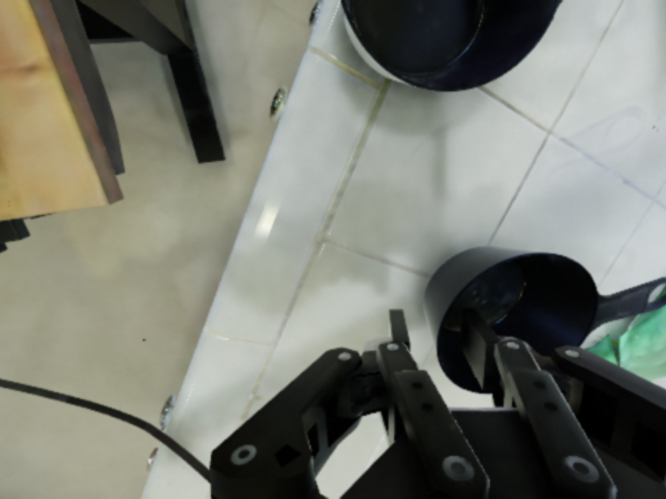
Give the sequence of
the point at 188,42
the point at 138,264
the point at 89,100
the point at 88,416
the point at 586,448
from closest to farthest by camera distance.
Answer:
the point at 586,448, the point at 89,100, the point at 188,42, the point at 138,264, the point at 88,416

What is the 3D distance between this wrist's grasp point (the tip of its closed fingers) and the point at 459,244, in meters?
0.063

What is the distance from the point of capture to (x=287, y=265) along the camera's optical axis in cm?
18.8

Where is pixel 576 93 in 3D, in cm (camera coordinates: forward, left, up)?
(17.8, -14.5, 9.3)

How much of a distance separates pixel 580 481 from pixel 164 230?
3.801 ft

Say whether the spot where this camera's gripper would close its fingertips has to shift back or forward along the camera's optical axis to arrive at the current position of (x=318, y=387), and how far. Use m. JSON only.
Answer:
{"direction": "back", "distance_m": 0.063}

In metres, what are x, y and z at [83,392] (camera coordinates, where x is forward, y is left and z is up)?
(1.214, 0.819, -0.483)

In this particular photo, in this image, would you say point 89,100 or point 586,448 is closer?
point 586,448

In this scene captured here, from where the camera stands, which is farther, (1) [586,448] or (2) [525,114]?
(2) [525,114]

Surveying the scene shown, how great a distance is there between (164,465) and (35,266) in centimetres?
112.3

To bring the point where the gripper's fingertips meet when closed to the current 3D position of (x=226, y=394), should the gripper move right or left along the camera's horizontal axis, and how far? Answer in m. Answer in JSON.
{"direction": "left", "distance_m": 0.115}

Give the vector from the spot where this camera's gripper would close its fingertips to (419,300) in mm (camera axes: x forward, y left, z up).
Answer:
(45, -6, 6)

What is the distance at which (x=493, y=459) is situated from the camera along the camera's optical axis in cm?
7.2

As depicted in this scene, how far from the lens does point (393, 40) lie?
0.155 meters

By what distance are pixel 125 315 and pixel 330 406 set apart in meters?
1.220

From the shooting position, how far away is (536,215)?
0.201 m

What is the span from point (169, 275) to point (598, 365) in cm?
118.4

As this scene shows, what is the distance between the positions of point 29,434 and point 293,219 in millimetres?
1575

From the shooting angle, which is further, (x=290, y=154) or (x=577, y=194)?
(x=577, y=194)

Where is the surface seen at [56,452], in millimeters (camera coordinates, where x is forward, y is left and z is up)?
(1274, 948, -710)

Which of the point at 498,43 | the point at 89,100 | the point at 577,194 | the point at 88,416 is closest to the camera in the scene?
the point at 498,43

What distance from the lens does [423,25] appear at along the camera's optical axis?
0.507ft

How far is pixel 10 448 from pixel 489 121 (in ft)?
5.692

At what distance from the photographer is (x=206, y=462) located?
22.5 cm

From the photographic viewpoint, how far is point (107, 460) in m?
1.318

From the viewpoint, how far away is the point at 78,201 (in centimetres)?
28.0

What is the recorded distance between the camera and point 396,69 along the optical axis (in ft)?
0.524
